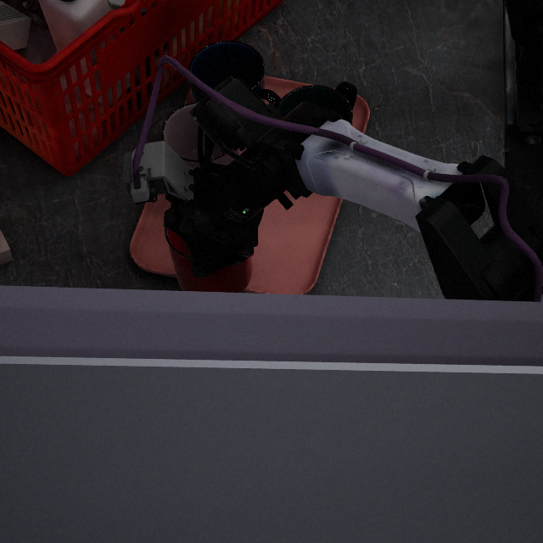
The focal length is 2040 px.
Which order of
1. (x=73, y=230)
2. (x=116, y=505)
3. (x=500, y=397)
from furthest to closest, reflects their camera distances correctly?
(x=73, y=230) > (x=116, y=505) > (x=500, y=397)

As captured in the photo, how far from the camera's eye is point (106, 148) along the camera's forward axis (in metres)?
2.42

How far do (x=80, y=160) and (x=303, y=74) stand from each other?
0.975ft

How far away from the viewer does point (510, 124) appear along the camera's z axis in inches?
95.17

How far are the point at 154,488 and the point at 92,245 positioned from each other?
1.09 meters

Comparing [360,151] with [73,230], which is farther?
[73,230]

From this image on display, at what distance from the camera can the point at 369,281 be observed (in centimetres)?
229.9

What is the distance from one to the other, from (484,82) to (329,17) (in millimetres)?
215

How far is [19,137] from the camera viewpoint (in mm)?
2418

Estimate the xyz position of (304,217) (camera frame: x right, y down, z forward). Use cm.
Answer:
(3.8, -6.2, 234.8)

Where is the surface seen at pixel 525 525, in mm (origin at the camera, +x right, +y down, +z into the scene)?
(161, 161, 1294)

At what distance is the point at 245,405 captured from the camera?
1189 millimetres

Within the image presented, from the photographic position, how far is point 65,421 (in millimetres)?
1213

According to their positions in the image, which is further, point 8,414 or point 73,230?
point 73,230

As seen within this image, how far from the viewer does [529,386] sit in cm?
115.6

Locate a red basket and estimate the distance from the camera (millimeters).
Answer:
(47, 75), 2186 millimeters

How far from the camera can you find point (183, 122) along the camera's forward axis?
2356mm

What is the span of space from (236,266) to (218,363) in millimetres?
1027
